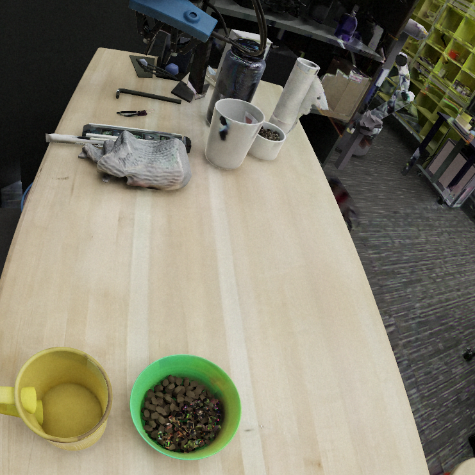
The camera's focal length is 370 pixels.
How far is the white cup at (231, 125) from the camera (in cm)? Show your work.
Physical span ~ 14.3 cm
Edges: (211, 163), (245, 101)
Span in the image = sqrt((245 - 211)**2 + (163 - 101)**2) = 71 px
Depth = focal length * physical span / span in the image = 370 * 14.3 / 71 = 74.5 cm
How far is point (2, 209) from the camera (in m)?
1.577
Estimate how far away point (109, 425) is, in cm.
35.2
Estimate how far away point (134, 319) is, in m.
0.451
